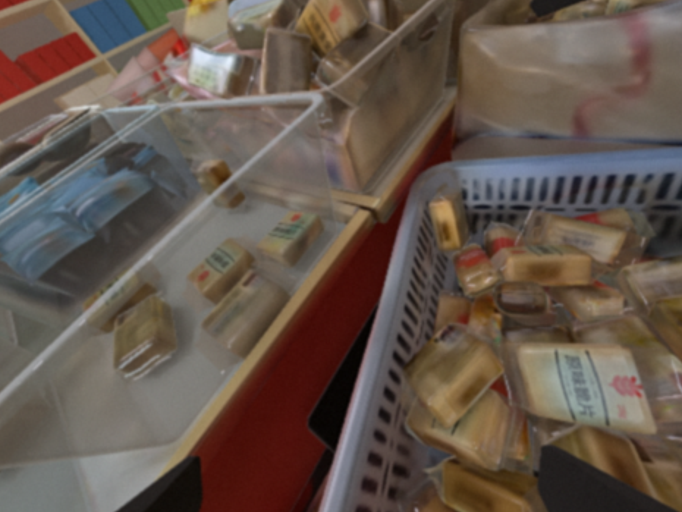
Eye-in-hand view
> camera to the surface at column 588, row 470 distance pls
The depth is 6.5 cm.
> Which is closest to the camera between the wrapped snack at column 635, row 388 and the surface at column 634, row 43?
The closer one is the wrapped snack at column 635, row 388.
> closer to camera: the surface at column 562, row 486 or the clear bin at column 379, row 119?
It looks like the surface at column 562, row 486 is nearer.
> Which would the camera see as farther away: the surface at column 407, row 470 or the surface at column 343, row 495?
the surface at column 407, row 470
